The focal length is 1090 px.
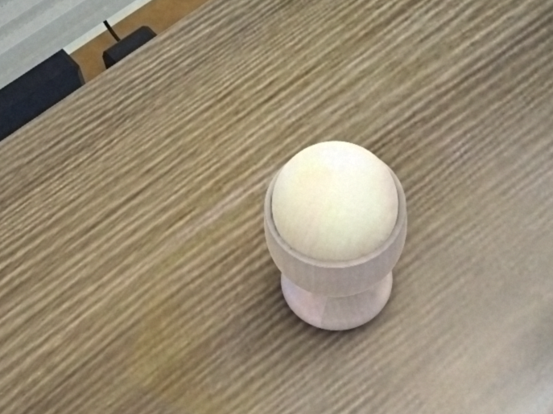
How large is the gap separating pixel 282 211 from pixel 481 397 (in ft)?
0.34

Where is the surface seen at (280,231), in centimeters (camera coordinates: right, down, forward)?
(0.1, 0.8, 35.9)

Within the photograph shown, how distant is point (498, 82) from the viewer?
45.9 cm

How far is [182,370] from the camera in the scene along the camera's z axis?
40.2cm

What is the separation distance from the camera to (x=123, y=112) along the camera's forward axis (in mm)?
462

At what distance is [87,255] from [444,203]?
0.14 meters

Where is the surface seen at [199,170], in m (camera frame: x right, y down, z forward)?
(-0.032, -0.015, 0.445)

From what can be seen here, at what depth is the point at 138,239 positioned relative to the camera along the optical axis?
43.1cm

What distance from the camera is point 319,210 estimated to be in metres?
0.34

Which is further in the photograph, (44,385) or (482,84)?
(482,84)

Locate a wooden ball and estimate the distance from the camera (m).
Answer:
[352, 207], 0.344 m

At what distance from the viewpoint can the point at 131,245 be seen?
42.9 centimetres

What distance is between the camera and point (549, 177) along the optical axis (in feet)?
1.42

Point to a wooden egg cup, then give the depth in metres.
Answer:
(319,301), 0.403 metres

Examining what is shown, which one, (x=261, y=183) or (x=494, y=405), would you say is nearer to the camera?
(x=494, y=405)

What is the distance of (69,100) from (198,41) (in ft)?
0.20

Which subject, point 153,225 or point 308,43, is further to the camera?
point 308,43

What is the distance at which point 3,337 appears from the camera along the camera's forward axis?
413 millimetres

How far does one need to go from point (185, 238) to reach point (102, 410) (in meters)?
0.08
